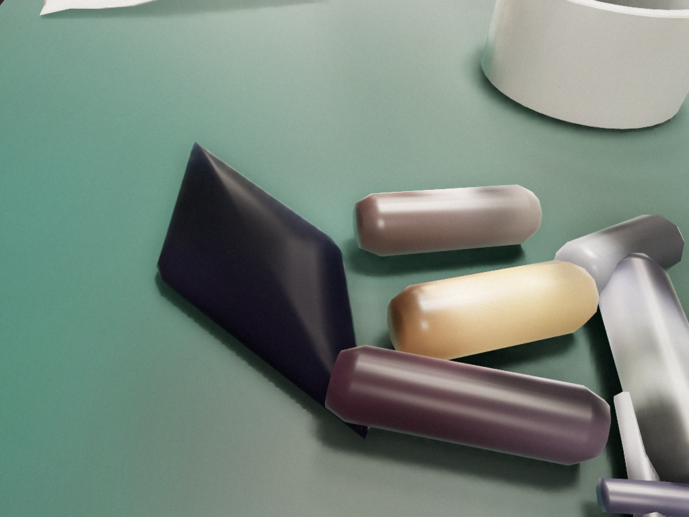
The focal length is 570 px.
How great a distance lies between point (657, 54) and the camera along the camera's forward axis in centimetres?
20.8

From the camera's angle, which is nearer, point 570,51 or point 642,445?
point 642,445

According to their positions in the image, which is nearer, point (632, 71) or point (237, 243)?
point (237, 243)

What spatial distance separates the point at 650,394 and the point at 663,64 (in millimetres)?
146

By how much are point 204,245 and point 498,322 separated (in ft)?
0.254

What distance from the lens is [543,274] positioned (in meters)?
0.138

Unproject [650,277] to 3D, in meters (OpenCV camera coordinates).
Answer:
(0.076, 0.005, 0.142)

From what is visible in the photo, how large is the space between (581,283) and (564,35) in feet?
0.389

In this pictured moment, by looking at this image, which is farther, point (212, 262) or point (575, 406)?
point (212, 262)

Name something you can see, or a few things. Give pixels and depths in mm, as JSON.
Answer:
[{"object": "dark flat block", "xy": [229, 242], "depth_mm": 153}, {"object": "rounded cylinders", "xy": [437, 398], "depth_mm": 114}]

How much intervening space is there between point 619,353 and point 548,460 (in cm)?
3.4

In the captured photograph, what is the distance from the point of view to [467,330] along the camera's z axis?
0.424 feet

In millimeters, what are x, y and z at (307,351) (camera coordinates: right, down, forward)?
(-9, 21, 130)

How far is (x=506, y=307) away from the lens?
0.433 ft

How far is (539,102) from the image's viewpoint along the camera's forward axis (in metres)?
0.232

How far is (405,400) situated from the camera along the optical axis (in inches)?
4.49

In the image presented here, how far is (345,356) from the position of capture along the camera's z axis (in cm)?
11.9

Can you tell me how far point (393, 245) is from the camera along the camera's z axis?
0.155 m
